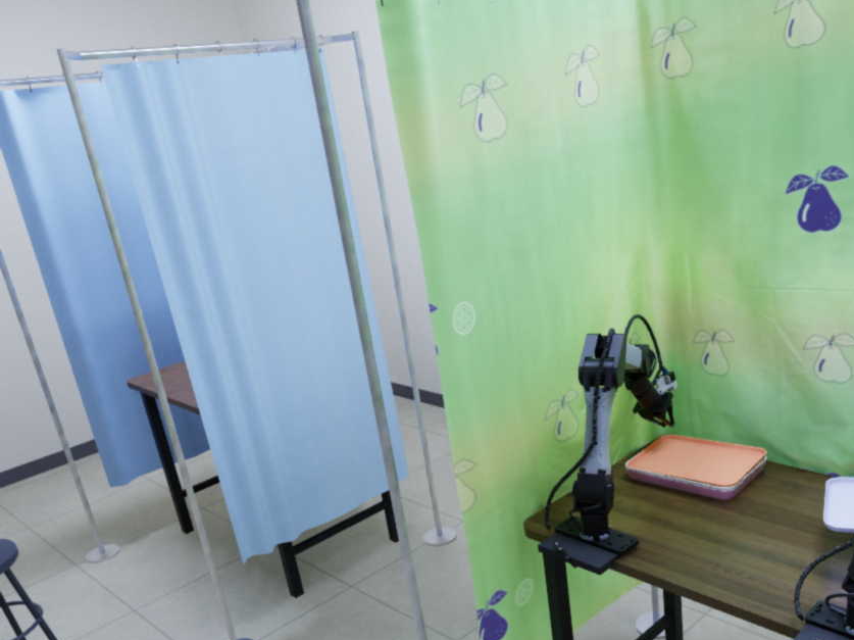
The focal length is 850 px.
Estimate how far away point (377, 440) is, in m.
3.27
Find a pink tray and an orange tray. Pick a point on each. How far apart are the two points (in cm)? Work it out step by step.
Pink tray: pixel (656, 481), depth ~ 215.1 cm
Orange tray: pixel (664, 453), depth ~ 226.3 cm
Gap in the image plane ~ 7.8 cm
Depth gap = 226.3 - 215.1 = 11.2 cm
Distance = sqrt(gap in the image plane**2 + depth gap**2) = sqrt(7.8**2 + 11.2**2) = 13.6 cm
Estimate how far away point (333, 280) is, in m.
3.00
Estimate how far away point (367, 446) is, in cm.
324.7
